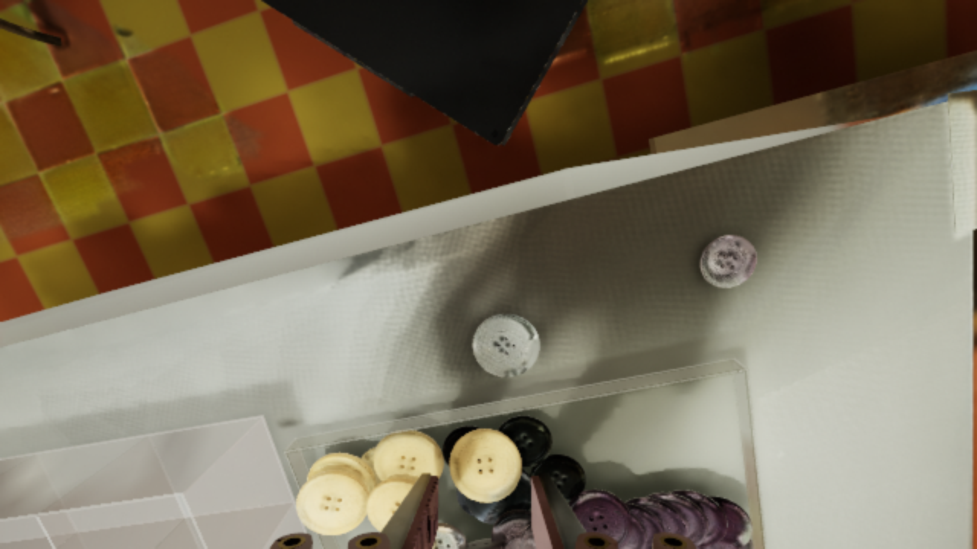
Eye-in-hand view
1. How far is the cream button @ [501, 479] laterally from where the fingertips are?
7 mm right
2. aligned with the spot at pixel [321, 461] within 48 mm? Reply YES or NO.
NO
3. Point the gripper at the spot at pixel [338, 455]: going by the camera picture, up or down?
Up
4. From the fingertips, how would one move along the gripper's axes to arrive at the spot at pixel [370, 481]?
49 mm left, 3 mm up and 14 mm forward
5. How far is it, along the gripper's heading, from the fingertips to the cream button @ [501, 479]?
6 mm
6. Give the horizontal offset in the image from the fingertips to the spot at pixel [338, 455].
62 mm left
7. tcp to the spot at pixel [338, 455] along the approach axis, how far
11 mm
